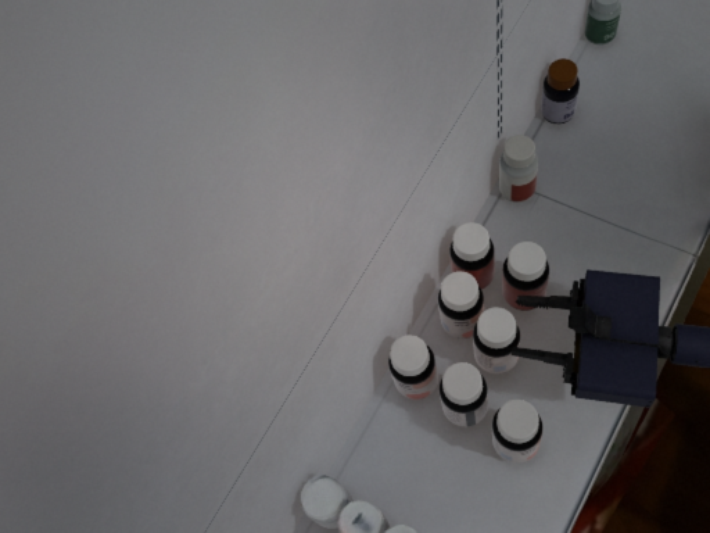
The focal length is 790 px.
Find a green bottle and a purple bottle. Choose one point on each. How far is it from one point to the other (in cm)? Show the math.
Green bottle: at (599, 32), depth ~ 121.1 cm
Purple bottle: at (559, 113), depth ~ 116.1 cm
Gap across the image ~ 15.3 cm
Depth gap = 121.1 - 116.1 = 5.0 cm
Straight-line distance = sqrt(gap across the image**2 + depth gap**2) = sqrt(15.3**2 + 5.0**2) = 16.1 cm
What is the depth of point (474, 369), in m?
0.935
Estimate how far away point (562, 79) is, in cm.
110.4
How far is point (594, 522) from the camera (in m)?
1.745
